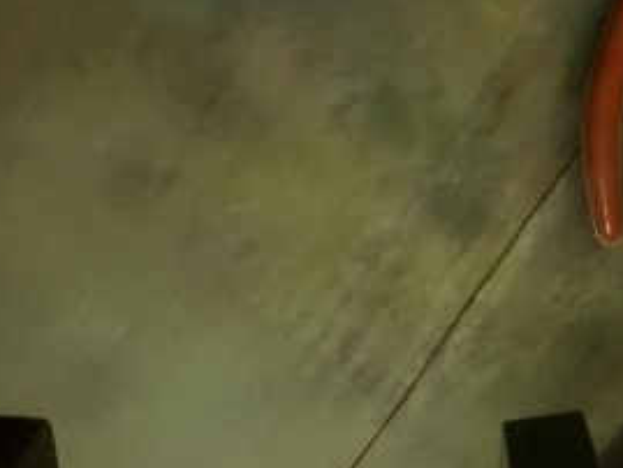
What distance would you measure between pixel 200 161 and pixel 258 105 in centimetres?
2.0

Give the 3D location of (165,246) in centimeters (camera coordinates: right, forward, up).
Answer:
(-3.6, 28.6, -0.3)

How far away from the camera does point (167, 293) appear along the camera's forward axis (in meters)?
0.29

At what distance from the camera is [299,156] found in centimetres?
27.7

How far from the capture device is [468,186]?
27.8 cm

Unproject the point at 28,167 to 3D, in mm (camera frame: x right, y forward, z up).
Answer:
(-68, 282, 16)

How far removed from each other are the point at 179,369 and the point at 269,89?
0.254 ft

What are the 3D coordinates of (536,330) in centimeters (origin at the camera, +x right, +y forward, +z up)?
(5.8, 28.8, -2.5)

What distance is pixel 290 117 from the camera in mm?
275

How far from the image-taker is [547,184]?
10.88 inches

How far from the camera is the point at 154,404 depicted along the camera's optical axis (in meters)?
0.30

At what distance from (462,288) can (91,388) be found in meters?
0.10

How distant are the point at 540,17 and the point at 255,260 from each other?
0.09m

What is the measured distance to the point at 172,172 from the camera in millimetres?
280

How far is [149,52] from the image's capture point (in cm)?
27.2

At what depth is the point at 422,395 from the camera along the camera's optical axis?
0.970ft

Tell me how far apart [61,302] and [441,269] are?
3.79 inches
